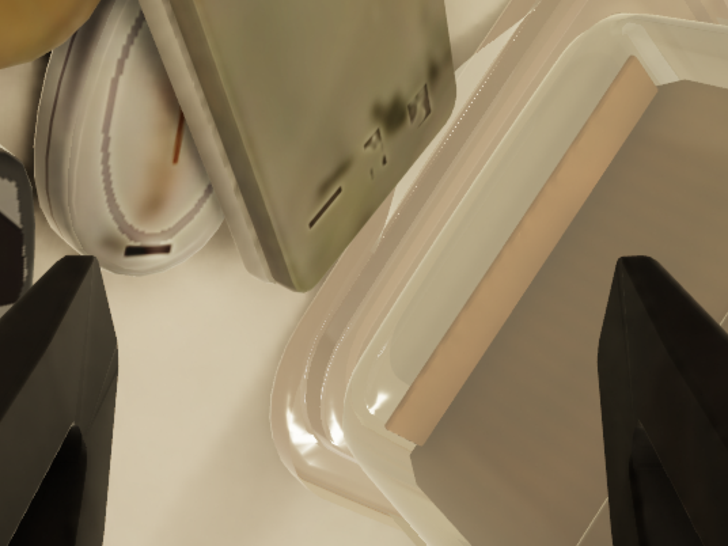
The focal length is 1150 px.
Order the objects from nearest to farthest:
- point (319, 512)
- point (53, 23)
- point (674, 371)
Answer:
point (674, 371)
point (53, 23)
point (319, 512)

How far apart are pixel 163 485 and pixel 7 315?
20.6 cm

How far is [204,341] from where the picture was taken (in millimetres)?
276

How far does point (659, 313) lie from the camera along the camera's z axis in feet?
0.295

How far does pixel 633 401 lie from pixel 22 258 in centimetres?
14.2

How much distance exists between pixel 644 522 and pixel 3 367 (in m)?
0.052

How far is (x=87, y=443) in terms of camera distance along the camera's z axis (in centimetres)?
9.8

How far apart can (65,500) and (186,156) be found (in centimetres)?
13.8

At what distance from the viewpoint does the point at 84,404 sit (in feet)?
0.319

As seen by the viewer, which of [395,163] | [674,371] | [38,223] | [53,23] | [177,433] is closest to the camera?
[674,371]

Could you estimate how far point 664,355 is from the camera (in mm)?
86

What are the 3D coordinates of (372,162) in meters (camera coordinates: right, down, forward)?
(0.002, -0.024, 0.253)

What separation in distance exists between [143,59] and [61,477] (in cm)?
12.8

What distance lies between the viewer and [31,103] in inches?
8.59

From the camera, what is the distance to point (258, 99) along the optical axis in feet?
0.688

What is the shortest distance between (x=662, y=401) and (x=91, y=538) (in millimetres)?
50

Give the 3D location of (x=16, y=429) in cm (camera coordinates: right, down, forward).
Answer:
(-2.4, 1.1, 8.0)

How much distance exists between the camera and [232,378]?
0.288 metres

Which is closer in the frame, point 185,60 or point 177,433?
point 185,60

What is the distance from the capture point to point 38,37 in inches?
7.74

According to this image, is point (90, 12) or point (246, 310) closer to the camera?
point (90, 12)

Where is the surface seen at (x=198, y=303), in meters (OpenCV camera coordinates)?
(-0.039, 0.007, 0.269)

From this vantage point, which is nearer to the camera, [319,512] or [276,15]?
[276,15]
